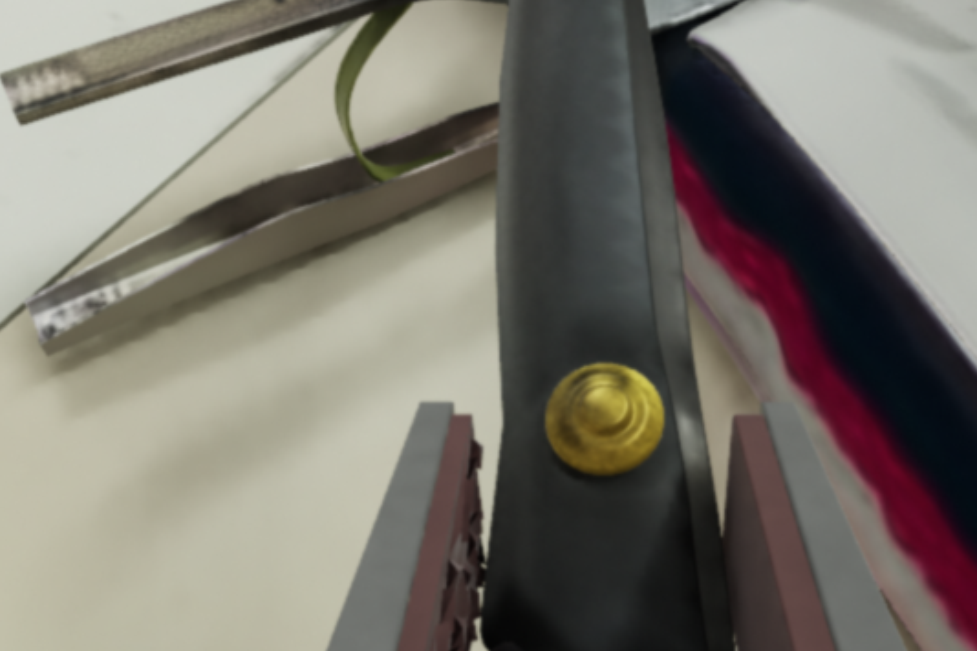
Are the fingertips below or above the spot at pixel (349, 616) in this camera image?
above
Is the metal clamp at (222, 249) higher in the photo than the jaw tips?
yes
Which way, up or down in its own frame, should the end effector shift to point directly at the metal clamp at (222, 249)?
down
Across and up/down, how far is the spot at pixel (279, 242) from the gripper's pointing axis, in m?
left by 0.083 metres, down by 0.033 metres
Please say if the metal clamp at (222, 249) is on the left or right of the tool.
left
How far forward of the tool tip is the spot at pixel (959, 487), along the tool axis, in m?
approximately 0.076 metres
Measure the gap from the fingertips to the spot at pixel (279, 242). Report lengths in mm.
approximately 189 millimetres
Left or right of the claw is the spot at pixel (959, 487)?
right
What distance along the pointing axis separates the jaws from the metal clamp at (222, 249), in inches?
approximately 6.2 inches
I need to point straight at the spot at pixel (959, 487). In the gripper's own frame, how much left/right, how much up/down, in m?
right by 0.072 metres, down by 0.051 metres
